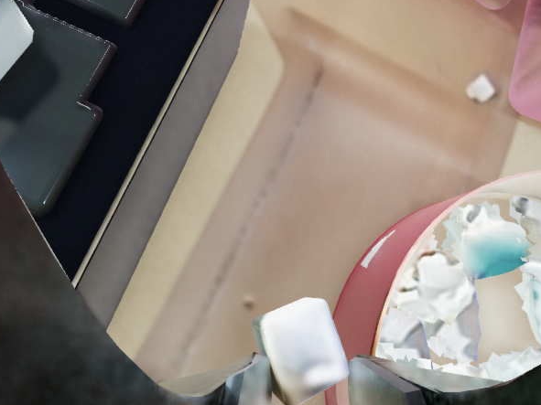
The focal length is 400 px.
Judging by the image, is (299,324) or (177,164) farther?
(177,164)

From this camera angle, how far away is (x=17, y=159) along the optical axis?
14.8 cm

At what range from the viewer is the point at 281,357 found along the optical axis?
0.101 metres

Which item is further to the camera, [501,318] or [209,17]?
[501,318]

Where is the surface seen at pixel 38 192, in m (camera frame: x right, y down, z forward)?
(-0.080, -0.003, 0.147)

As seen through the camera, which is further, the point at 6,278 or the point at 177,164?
the point at 177,164

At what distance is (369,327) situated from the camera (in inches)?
8.62

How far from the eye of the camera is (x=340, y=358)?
4.09 inches

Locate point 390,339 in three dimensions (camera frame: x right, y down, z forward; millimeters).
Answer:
(82, 94, 270)

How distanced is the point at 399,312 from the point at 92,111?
0.228 meters

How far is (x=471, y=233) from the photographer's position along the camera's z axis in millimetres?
287

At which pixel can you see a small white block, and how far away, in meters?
(286,332), 0.102 meters

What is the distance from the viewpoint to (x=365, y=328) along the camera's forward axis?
22.4 centimetres

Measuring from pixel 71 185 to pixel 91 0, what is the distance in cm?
7.5

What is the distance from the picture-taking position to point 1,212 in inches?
0.63

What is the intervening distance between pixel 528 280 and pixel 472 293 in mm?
50

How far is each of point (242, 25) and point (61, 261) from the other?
195mm

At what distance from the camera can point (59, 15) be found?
6.54 inches
